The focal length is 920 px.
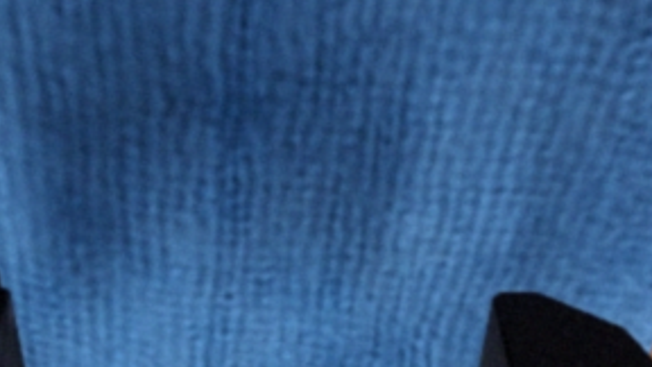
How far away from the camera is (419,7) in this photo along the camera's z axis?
3.42 inches

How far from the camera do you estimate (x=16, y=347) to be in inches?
3.45

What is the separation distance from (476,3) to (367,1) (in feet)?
0.034

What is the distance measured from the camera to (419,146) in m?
0.097

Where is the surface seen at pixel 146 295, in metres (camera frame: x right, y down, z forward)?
(-0.021, 0.013, 0.107)

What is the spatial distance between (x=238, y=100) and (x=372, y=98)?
0.013 m

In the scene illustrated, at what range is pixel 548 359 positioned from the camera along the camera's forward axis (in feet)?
0.267

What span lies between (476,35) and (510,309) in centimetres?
2.6

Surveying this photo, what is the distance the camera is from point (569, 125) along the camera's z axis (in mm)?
97

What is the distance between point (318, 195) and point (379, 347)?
0.085 ft

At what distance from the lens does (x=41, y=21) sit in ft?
0.277

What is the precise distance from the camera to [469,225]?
0.104 metres

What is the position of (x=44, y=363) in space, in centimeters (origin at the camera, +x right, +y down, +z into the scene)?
(-3.5, 2.3, 11.4)

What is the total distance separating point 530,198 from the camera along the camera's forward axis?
0.103 meters

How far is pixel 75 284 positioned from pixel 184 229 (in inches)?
0.61

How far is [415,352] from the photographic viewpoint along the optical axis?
11.7cm

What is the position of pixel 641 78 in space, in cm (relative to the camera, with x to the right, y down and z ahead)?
(3.1, -1.1, 9.4)
